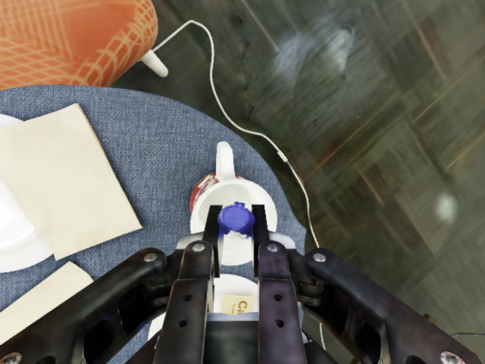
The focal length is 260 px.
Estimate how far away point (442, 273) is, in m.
1.384
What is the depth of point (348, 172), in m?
1.187
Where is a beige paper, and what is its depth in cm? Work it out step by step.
Pixel: (74, 203)
Edges: (30, 119), (93, 245)
Apparent size = √((93 − 30)² + (245 − 119)²) = 141 px
Real size ≈ 16.2 cm
Distance = focal length × real size ÷ apparent size = 260 × 16.2 ÷ 141 = 29.9 cm
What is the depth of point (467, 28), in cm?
120.4
